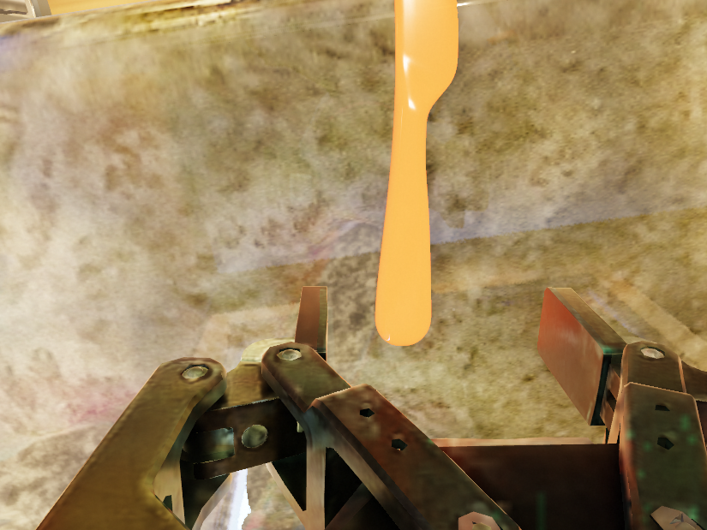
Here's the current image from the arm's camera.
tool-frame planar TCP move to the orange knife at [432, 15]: 7 mm right and 84 mm up
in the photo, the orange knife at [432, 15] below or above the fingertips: above
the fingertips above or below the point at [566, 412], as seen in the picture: above
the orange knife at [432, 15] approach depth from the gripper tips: 55 mm
